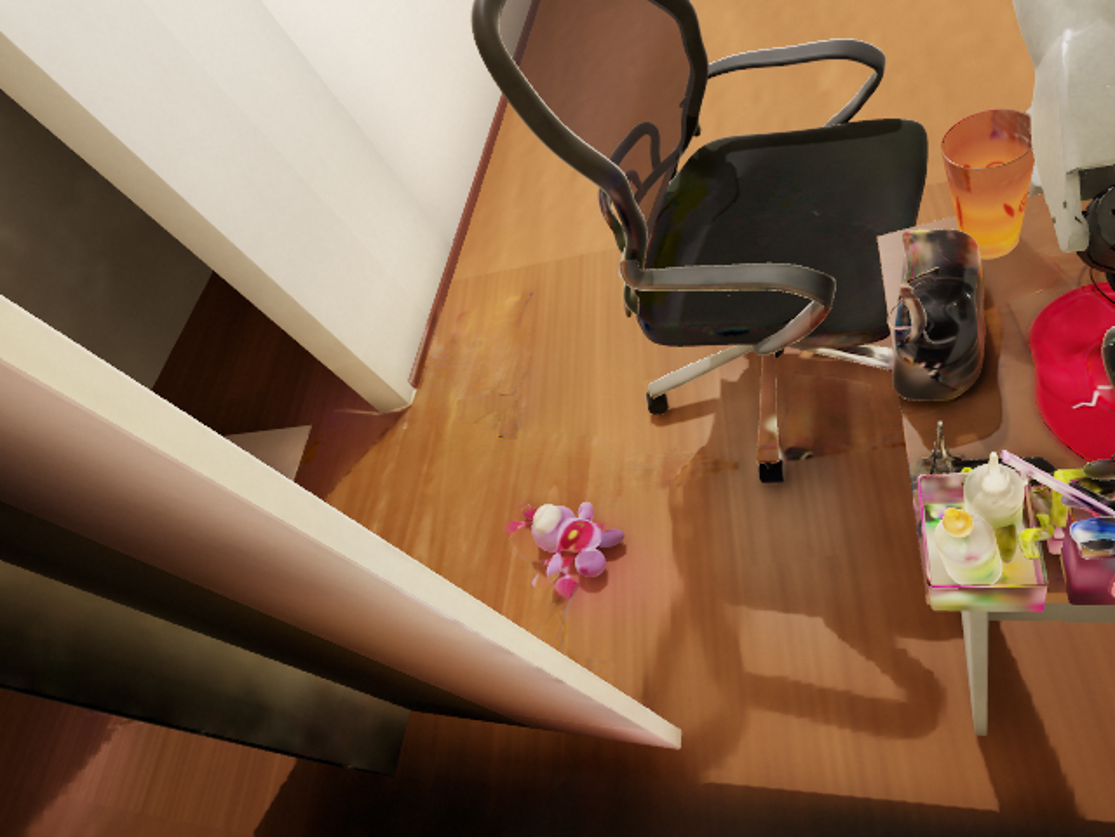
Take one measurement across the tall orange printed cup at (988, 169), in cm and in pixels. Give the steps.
True size: about 15.5 cm
Endpoints: (984, 112), (996, 257)
Size in pixels = sqrt((996 - 984)^2 + (257 - 112)^2) = 145 px
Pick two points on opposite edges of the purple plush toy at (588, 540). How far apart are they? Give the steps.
True size: about 19.0 cm
Endpoints: (536, 542), (623, 539)
Size in pixels = sqrt((623 - 536)^2 + (542 - 539)^2) = 87 px
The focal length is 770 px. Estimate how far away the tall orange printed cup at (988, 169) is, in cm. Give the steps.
Distance from the camera = focal length * true size / size in pixels = 770 * 15.5 / 145 = 82.3 cm
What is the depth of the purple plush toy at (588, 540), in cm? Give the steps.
Distance from the camera = focal length * true size / size in pixels = 770 * 19.0 / 87 = 168.2 cm
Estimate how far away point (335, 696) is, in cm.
149.2
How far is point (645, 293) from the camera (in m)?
1.387
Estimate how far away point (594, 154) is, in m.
1.102
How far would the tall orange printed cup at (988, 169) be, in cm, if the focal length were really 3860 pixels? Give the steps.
Distance from the camera = focal length * true size / size in pixels = 3860 * 15.5 / 145 = 412.6 cm
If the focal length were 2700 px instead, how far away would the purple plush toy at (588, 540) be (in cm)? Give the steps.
Distance from the camera = focal length * true size / size in pixels = 2700 * 19.0 / 87 = 589.7 cm
